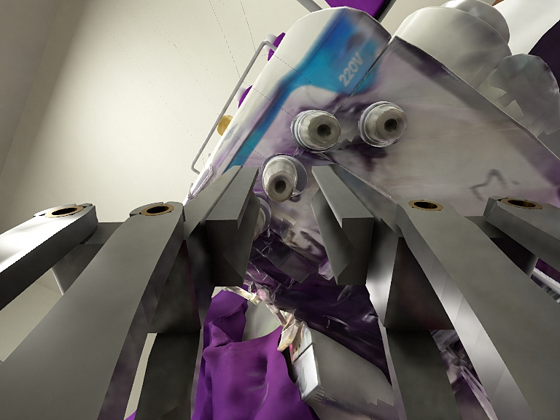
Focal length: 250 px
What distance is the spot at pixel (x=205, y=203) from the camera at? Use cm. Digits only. 6.7
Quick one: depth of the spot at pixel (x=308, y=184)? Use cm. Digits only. 17.0
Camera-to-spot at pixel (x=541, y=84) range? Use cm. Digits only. 16.7
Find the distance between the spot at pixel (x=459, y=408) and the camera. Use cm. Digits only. 15.3
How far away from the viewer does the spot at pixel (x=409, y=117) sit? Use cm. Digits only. 15.6
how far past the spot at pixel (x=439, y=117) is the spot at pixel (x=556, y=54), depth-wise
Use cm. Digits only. 9.6
